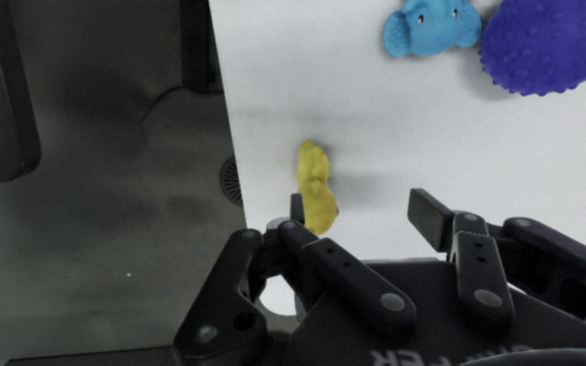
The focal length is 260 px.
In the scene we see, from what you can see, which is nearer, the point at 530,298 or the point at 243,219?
the point at 530,298

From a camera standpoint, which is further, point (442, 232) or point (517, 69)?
point (517, 69)

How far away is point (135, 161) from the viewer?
914mm

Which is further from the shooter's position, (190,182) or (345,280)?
(190,182)

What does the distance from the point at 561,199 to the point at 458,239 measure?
0.307 metres

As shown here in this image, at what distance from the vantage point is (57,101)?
83.8 cm

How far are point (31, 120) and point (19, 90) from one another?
0.058ft

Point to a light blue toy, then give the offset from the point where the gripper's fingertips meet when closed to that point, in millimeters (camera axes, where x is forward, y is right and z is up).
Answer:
(417,23), offset (32, 57, 134)

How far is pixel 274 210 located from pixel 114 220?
38.45 inches

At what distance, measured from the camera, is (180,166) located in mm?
924

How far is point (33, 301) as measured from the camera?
1.130 meters

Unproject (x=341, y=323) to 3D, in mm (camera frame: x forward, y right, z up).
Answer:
(71, 13, -38)

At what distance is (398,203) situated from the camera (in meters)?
0.287

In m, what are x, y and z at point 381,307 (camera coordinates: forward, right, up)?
(0.067, 0.023, -0.032)

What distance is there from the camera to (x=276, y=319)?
1.193m

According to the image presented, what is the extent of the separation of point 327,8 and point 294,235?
0.205 metres

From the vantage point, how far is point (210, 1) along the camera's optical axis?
21.7 centimetres

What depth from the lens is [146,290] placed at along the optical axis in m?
1.119
